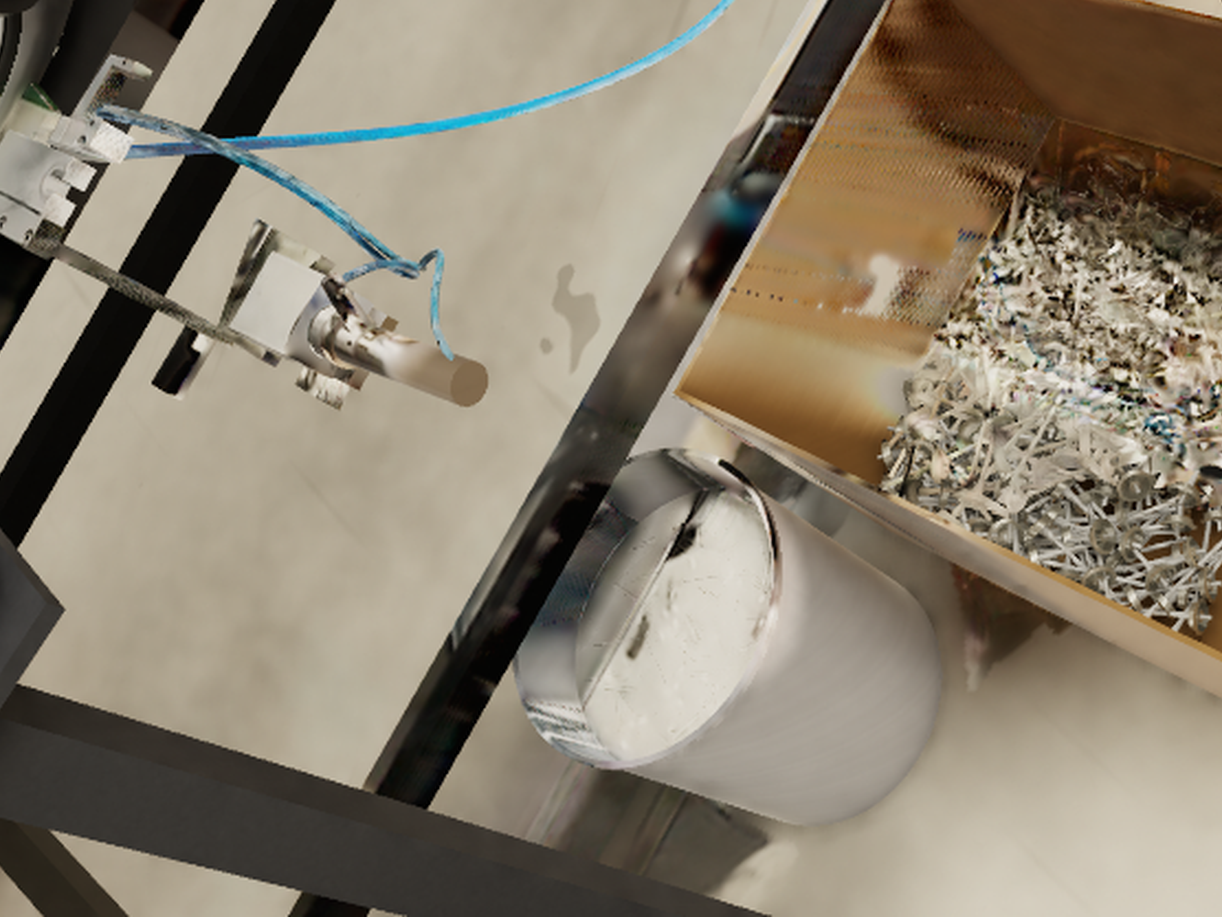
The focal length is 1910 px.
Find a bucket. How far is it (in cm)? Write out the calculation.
Location: (809, 713)
Edges: (672, 785), (817, 528)
Apparent size = sqrt((817 - 672)**2 + (785 - 528)**2) = 295 px
Physical size ~ 24.7 cm
Distance = focal length * physical size / apparent size = 1910 * 24.7 / 295 = 159.9 cm
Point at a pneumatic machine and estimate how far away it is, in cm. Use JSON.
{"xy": [282, 317], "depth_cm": 111.2}
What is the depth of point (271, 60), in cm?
207.0
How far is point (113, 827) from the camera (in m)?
1.11
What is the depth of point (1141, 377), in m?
1.64
